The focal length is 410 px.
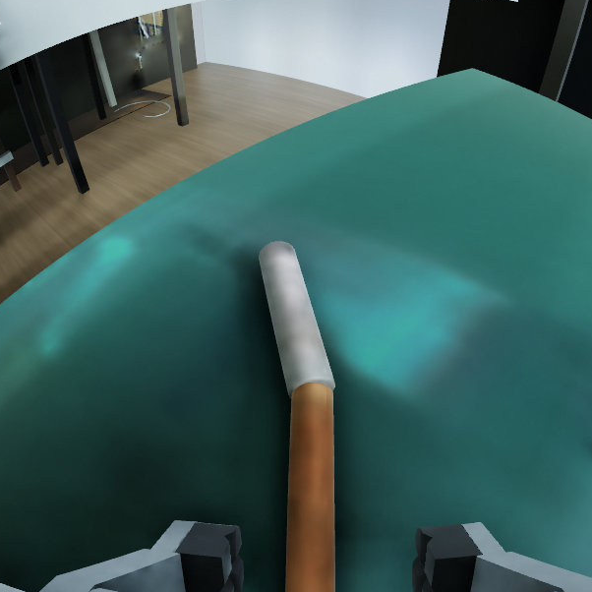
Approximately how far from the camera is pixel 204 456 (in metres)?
0.11

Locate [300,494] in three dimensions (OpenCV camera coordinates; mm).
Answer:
(1, 47, 91)

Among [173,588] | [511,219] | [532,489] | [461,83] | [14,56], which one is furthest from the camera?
[461,83]

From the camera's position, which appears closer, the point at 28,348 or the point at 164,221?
the point at 28,348

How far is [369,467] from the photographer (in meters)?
0.11

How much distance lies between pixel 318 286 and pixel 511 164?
0.17 metres

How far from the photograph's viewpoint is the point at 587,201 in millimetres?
214

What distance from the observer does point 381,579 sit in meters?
0.09

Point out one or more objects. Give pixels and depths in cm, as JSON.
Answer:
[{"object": "bent stick", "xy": [311, 515], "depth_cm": 8.7}]

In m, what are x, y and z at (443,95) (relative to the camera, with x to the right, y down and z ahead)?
(0.122, -0.178, 0.319)

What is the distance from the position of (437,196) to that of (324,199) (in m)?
0.06

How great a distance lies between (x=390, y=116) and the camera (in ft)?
0.90

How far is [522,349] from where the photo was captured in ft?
0.44

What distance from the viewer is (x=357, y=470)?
0.11 m

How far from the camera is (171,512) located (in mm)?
99

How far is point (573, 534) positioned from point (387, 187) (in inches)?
6.88

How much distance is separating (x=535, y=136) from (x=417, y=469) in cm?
29.2

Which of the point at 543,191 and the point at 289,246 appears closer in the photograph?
the point at 289,246
